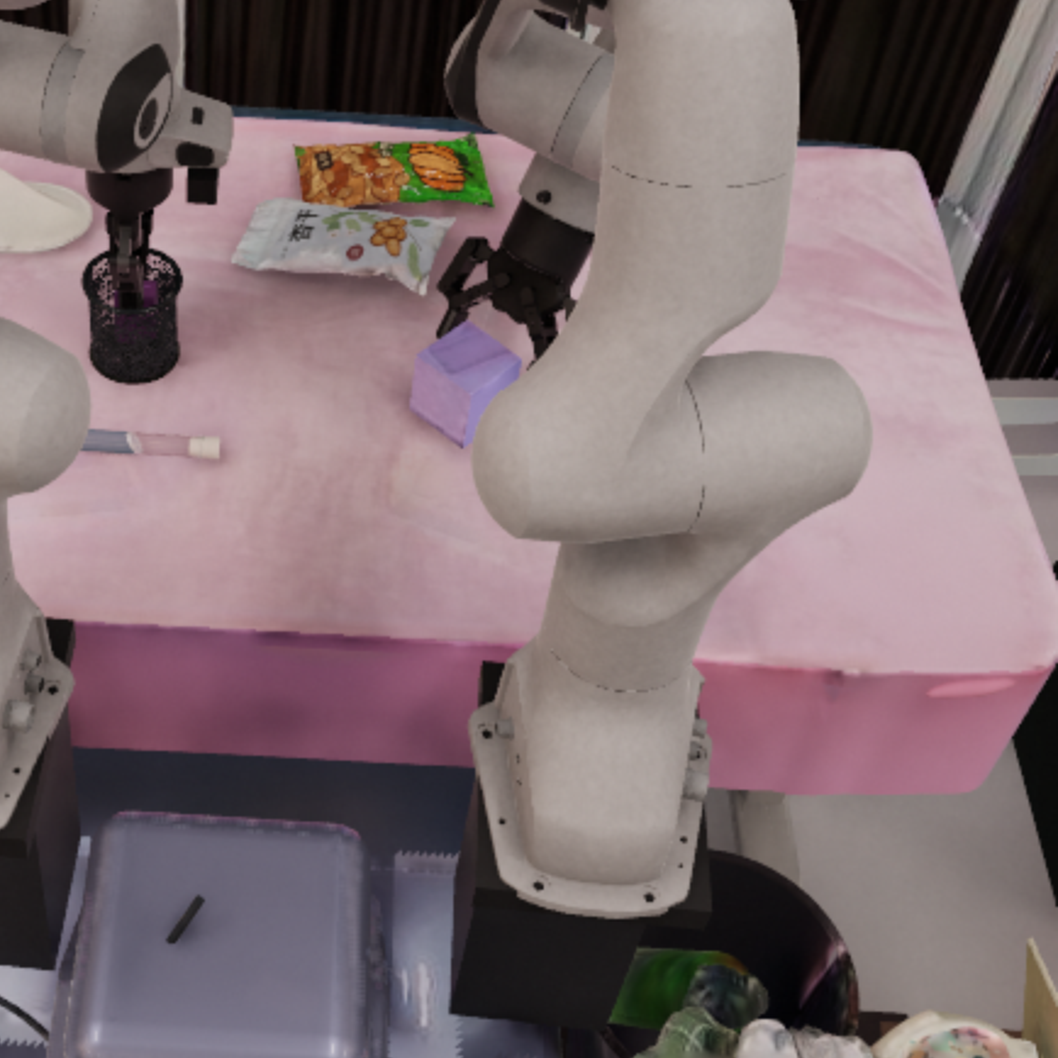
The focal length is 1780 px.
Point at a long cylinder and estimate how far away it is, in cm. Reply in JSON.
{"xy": [166, 444], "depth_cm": 157.6}
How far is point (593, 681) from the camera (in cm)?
124.2
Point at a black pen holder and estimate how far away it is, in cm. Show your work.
Location: (123, 354)
Edges: (90, 316), (177, 316)
Apparent span = 177 - 90 = 87 px
Actual span ~ 7.9 cm
Distance from the camera = focal length * actual span / apparent span = 1780 * 7.9 / 87 = 161.6 cm
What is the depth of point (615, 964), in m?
1.502
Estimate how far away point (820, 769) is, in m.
1.563
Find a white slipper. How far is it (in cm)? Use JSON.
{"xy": [47, 220], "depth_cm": 177.3}
